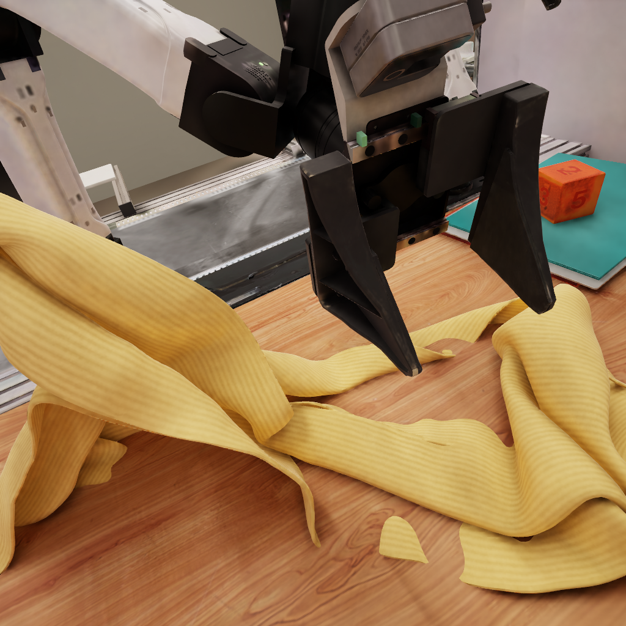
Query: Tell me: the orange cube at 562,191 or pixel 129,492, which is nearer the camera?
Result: pixel 129,492
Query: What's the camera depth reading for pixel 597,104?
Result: 73.4 centimeters
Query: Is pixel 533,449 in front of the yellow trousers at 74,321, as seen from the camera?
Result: no
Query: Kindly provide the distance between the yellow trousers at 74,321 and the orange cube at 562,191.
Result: 58.7 centimeters
